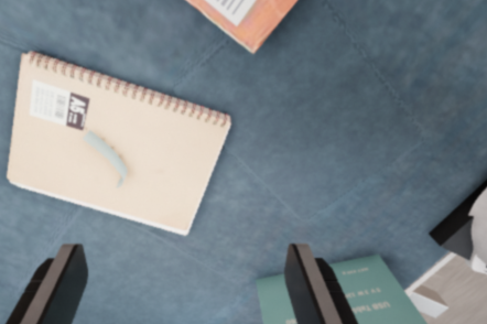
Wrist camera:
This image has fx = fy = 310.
To center the gripper on the notebook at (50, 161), go left or right?

left

Is the curled strip sitting left or right of the fingertips?

left

How far is the surface at (357, 310) from the end effector fingertips (millimeters)?

306 mm

